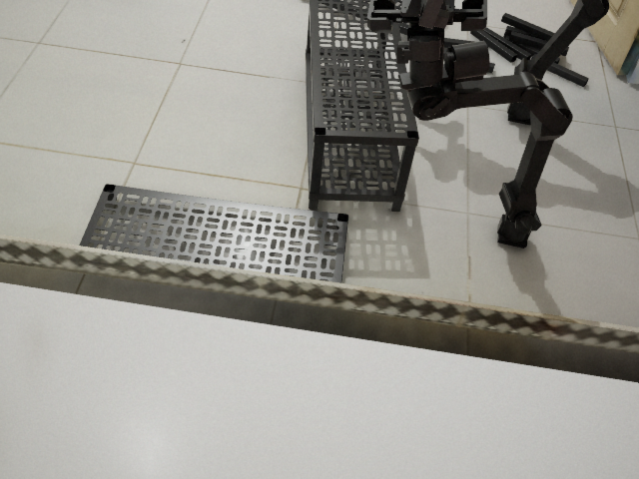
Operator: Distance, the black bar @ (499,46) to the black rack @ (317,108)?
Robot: 2.7 feet
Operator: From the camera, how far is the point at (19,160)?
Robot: 5.3 feet
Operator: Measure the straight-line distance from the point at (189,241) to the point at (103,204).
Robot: 0.7 feet
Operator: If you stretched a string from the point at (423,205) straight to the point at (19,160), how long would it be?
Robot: 3.2 feet
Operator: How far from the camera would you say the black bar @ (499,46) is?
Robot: 6.6 feet
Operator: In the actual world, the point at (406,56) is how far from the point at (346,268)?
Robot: 1.8 feet
